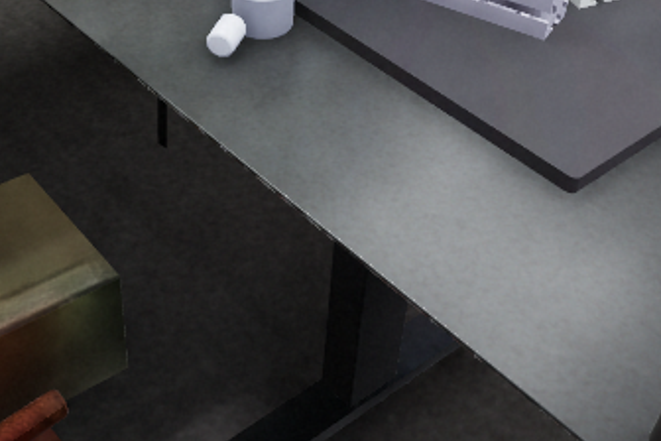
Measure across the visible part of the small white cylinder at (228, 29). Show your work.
Actual size ≈ 3.4 cm
Opposite edges: (214, 53), (237, 17)
Size in pixels = sqrt((237 - 214)^2 + (53 - 17)^2) = 43 px
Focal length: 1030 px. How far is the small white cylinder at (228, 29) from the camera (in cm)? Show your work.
Depth = focal length * actual size / size in pixels = 1030 * 3.4 / 43 = 81.4 cm
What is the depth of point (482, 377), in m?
1.462
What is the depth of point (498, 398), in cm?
143.5
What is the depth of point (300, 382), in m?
1.457
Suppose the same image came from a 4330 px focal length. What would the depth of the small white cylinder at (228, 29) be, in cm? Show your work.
Depth = focal length * actual size / size in pixels = 4330 * 3.4 / 43 = 342.4 cm
